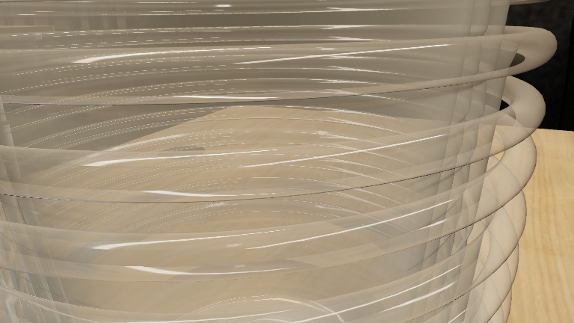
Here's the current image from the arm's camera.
Input: Estimate the camera's range to the spot at [572, 41]. Answer in a sentence.
Output: The spot at [572, 41] lies at roughly 100.5 cm from the camera.
Input: Please compare the spot at [554, 301] and the spot at [528, 259] and say which is nearer to the camera. Answer in a sentence.
Output: Of the spot at [554, 301] and the spot at [528, 259], the lower depth value goes to the spot at [554, 301].
Input: What is the distance between the camera and the spot at [568, 279]? Answer in a sentence.
Output: The camera sees the spot at [568, 279] at a depth of 22.5 cm.
Input: Say whether the spot at [544, 143] is located less than 100 cm from the camera that shot this. Return a boolean.
Output: true
Input: Quick one: depth of the spot at [559, 306]? Answer in a sentence.
Output: The distance between the lens and the spot at [559, 306] is 20.4 cm.
